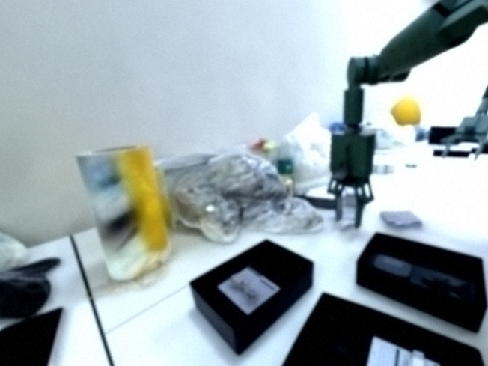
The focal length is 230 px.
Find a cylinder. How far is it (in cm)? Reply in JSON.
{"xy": [121, 215], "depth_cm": 40.9}
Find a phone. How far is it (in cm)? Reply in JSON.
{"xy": [16, 361], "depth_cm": 28.7}
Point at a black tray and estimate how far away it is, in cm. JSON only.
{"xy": [421, 271], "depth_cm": 41.3}
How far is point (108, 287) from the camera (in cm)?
42.3
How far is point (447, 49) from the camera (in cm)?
28.2
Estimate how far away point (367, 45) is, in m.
1.633
